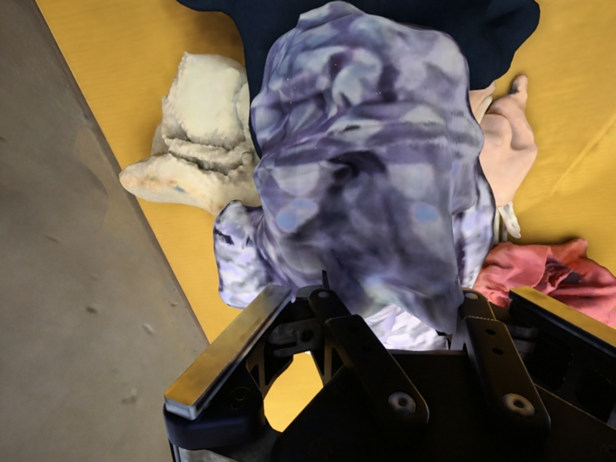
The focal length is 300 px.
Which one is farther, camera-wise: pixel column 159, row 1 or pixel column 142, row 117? pixel column 142, row 117
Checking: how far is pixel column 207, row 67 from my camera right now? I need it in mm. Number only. 215
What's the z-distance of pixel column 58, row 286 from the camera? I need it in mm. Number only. 237
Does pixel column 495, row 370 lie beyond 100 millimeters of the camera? no
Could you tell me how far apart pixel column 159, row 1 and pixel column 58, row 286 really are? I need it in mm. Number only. 235
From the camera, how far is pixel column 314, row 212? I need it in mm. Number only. 136
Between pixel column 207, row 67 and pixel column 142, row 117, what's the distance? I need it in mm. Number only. 108
